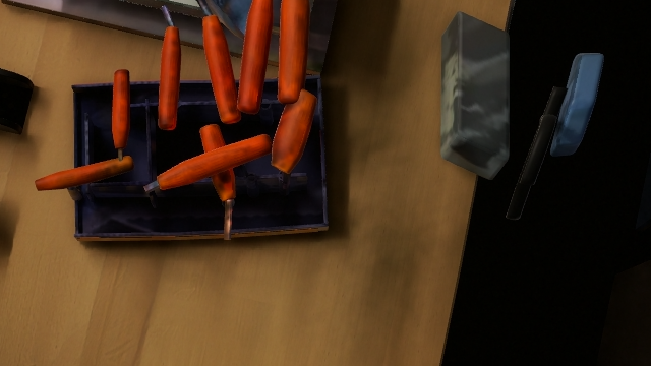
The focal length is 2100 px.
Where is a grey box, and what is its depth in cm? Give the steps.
Location: (466, 62)
Edge pixels: (475, 17), (475, 172)
Apparent size = 172 - 17 = 155 px
Physical size ~ 13.1 cm
Distance = focal length * physical size / apparent size = 2100 * 13.1 / 155 = 177.5 cm
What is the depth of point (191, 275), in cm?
176.9
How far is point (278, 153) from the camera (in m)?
1.546
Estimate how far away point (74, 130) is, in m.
1.772
